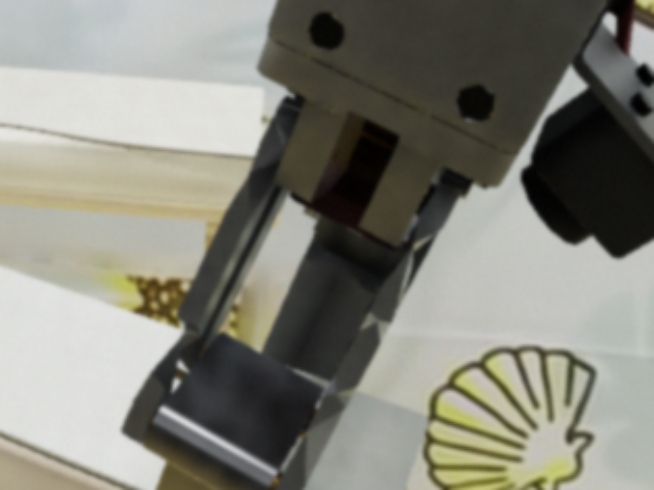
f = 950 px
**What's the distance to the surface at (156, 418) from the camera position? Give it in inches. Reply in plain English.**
The range from the camera to the surface at (156, 418) is 6.1 in.

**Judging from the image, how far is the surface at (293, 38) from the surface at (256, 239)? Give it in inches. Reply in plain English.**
The real-world distance between the surface at (293, 38) and the surface at (256, 239) is approximately 1.7 in.

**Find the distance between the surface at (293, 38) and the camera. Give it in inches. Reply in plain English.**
The camera is separated from the surface at (293, 38) by 5.4 in.

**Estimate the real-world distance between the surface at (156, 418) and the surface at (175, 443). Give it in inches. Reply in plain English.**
The straight-line distance between the surface at (156, 418) and the surface at (175, 443) is 0.2 in.

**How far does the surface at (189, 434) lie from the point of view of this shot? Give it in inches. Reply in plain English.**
The surface at (189, 434) sits 6.1 in from the camera.

